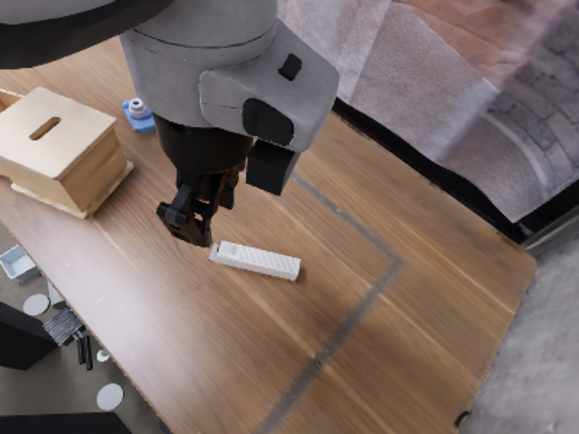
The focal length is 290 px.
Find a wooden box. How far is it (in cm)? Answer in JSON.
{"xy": [68, 183], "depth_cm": 46.3}
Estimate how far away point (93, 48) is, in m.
0.734
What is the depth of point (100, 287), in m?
0.476
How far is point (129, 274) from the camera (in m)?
0.492
